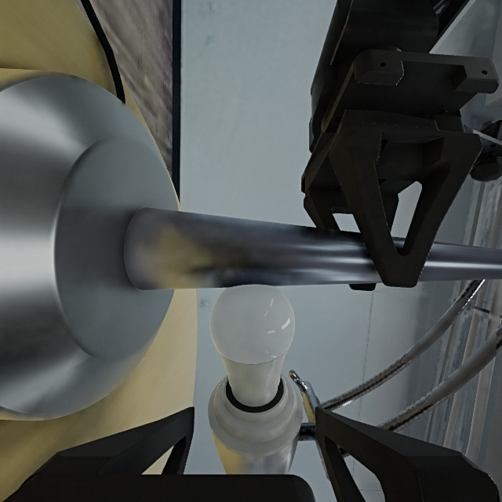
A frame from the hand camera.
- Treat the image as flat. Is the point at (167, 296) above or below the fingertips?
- Above.
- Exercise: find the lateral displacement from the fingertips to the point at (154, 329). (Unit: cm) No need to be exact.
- 6 centimetres to the left.
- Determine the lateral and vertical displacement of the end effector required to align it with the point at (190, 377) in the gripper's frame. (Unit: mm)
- 102 millimetres to the left; 78 millimetres down.
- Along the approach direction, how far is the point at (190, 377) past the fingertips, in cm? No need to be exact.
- 23 centimetres.
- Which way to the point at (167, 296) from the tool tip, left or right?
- Left.
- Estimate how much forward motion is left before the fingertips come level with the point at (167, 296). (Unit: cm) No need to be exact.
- 2 centimetres.
